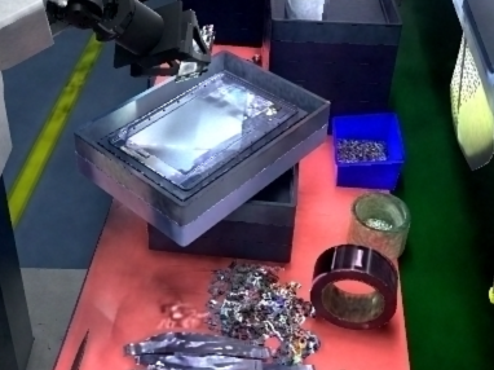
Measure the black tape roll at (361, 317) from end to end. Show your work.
Real size ≈ 11.4 cm
Opposite edges: (310, 287), (398, 287)
Size in pixels = 398 - 310 = 88 px
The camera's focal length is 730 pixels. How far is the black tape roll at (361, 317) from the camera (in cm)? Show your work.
Depth = focal length × real size / size in pixels = 730 × 11.4 / 88 = 94.6 cm
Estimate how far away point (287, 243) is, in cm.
105.4
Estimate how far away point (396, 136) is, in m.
1.25
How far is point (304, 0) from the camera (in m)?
1.21
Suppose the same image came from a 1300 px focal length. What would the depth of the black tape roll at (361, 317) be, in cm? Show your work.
Depth = focal length × real size / size in pixels = 1300 × 11.4 / 88 = 168.4 cm
